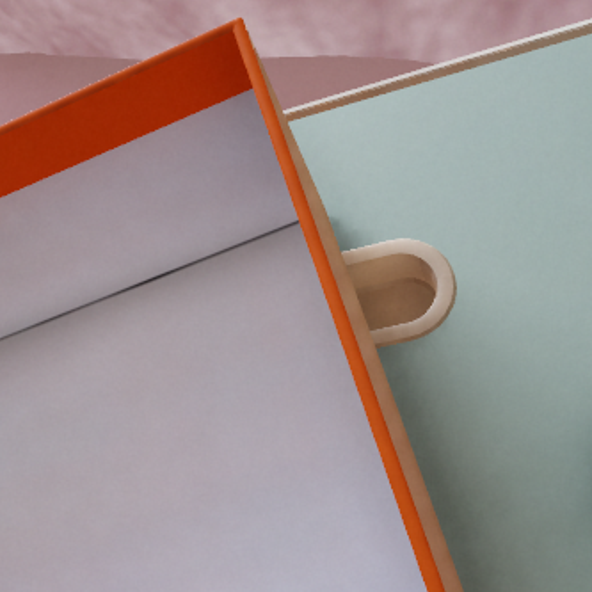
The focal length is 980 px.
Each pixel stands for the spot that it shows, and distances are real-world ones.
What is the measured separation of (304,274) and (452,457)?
2.01 inches

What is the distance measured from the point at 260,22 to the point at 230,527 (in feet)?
1.045

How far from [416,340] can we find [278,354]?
29 millimetres

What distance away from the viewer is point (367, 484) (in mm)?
200

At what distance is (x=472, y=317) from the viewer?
21.1 cm

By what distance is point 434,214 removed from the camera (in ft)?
0.729

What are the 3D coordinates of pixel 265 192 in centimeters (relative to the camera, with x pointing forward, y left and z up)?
(21.2, 0.7, 2.2)

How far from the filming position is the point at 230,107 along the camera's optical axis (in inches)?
7.19

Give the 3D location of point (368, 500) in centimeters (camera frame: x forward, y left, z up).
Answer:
(19.9, -1.4, -4.1)

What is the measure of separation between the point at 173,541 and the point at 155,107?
0.297 ft

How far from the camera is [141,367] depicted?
22.2 centimetres

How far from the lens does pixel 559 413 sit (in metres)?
0.200

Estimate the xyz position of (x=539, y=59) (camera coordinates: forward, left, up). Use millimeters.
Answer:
(231, -53, 52)

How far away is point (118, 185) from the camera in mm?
193

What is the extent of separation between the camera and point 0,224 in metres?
0.192

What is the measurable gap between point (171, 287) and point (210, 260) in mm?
11

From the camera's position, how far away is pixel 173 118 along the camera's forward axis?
180 millimetres
